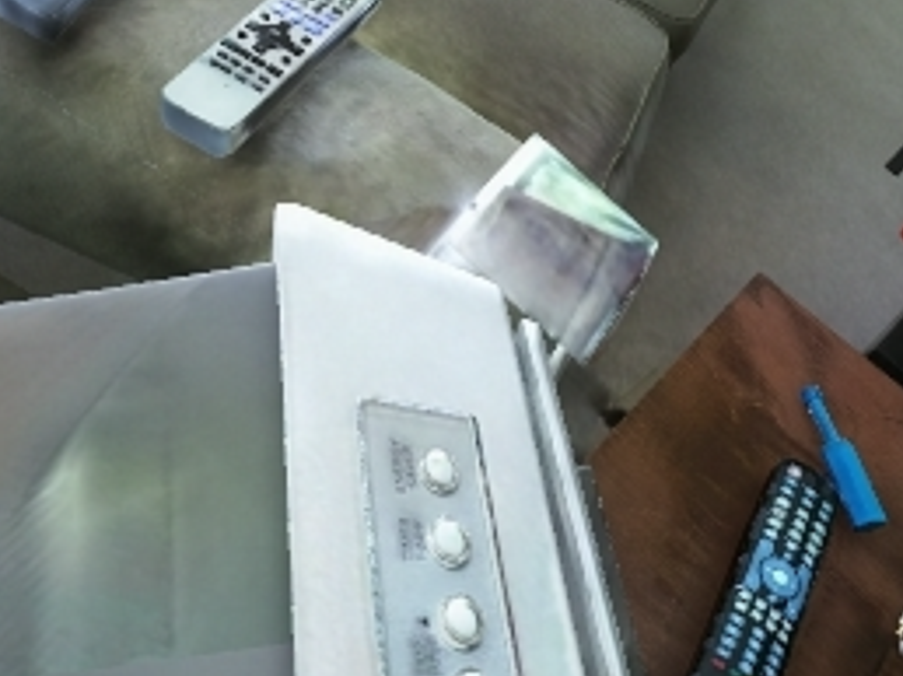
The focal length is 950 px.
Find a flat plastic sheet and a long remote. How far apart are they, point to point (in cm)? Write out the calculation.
Flat plastic sheet: at (519, 232), depth ≈ 56.3 cm
Long remote: at (750, 646), depth ≈ 55.8 cm
Offset across the image ≈ 27.8 cm
Depth offset = 56.3 - 55.8 = 0.5 cm
Distance = sqrt(offset across the image^2 + depth offset^2) = sqrt(27.8^2 + 0.5^2) = 27.8 cm
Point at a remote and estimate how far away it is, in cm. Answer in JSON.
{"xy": [218, 85], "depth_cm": 53.2}
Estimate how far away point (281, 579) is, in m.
0.29
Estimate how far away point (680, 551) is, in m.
0.62
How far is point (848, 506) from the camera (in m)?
0.67
